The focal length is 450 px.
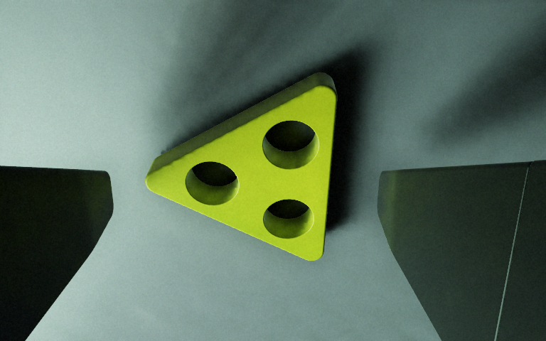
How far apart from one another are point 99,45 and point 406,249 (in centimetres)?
7.9

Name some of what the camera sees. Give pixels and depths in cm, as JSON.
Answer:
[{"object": "yellow triangle", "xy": [234, 143], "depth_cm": 10.4}]

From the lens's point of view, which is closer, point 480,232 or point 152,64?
point 480,232

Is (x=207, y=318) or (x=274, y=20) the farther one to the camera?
(x=207, y=318)

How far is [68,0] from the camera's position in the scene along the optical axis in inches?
3.79

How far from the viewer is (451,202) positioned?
0.07m

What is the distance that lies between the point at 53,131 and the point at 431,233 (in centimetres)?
9.2

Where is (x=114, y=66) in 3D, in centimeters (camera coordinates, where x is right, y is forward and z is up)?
(-3.7, 10.4, 2.4)

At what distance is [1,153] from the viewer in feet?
0.38

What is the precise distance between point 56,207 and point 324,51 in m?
0.06

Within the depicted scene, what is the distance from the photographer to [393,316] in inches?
5.91

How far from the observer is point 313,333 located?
6.11 inches

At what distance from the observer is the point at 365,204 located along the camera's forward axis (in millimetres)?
125

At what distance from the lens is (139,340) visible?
6.22 inches

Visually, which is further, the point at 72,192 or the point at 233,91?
the point at 233,91

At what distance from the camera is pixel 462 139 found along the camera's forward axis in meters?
0.11

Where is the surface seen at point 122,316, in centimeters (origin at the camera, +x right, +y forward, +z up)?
(-5.0, 15.1, -4.9)

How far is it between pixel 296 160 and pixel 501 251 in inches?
2.33
